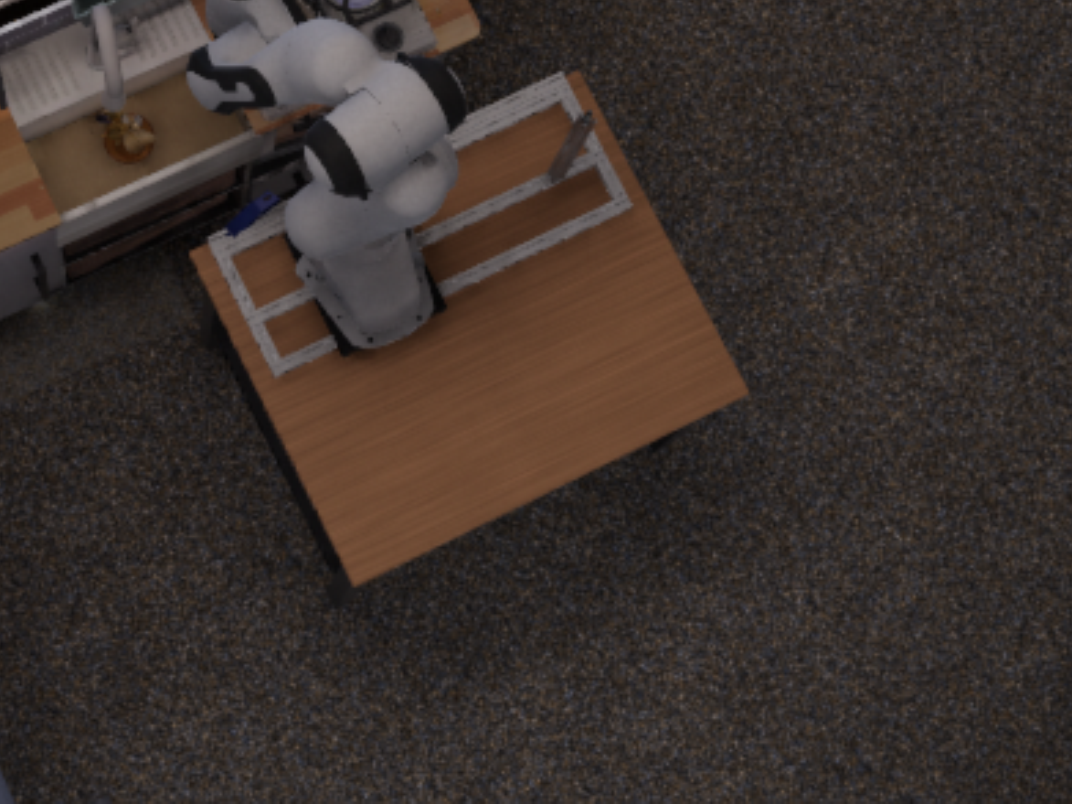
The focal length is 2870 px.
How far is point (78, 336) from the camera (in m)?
4.787
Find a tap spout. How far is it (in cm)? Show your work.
Location: (105, 42)
Opposite edges: (97, 5), (116, 112)
Span in pixels = √((116 - 97)² + (112 - 5)²) = 109 px
Actual span ≈ 16.0 cm
Depth = focal length · actual span / span in pixels = 2870 · 16.0 / 109 = 421.3 cm
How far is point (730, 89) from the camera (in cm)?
493.3
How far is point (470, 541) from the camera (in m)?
4.740
